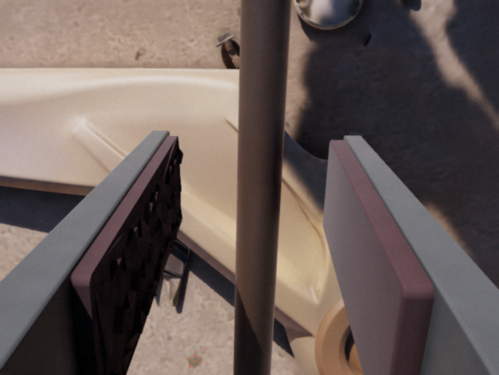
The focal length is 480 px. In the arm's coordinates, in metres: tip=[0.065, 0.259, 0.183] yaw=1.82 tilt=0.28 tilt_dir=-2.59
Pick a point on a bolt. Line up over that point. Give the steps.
Bolt: at (229, 45)
Where the gripper would land: (284, 153)
Error right in the image ≈ -0.041 m
Error up in the image ≈ 0.070 m
Image right, in the arm's axes = (cos(yaw), sin(yaw)) = (cos(1.82), sin(1.82)) = (-0.247, 0.969)
Image up, in the arm's axes = (-sin(yaw), cos(yaw)) = (-0.969, -0.247)
Move = error right × image right + error up × image up = -0.041 × (-0.247, 0.969) + 0.070 × (-0.969, -0.247) = (-0.058, -0.057) m
New position = tip + move = (0.065, 0.259) + (-0.058, -0.057) = (0.007, 0.202) m
Distance to move = √((-0.058)² + (-0.057)²) = 0.081 m
Lined up already (within 0.02 m)? 0.081 ≥ 0.02, so no
